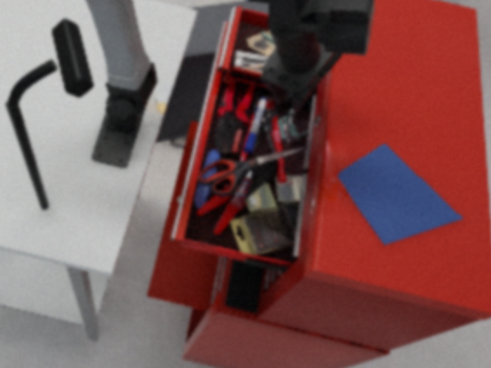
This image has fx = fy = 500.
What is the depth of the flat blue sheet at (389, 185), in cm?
74.5
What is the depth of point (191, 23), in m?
1.089
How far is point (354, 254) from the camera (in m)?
0.707
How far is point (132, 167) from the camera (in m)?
0.921
